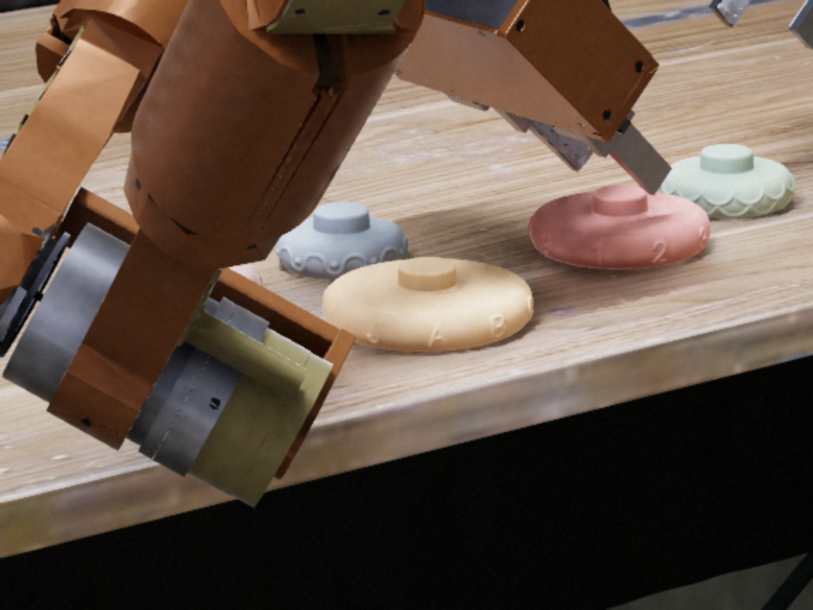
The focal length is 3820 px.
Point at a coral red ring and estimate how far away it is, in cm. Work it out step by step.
Location: (618, 242)
Opposite edges: (527, 227), (709, 227)
Size in pixels = 709 − 527 = 182 px
Real size ≈ 8.6 cm
Distance from the camera = focal length × real size / size in pixels = 3820 × 8.6 / 182 = 180.5 cm
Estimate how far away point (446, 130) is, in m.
2.021
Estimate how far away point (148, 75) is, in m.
1.437
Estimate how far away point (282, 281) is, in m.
1.768
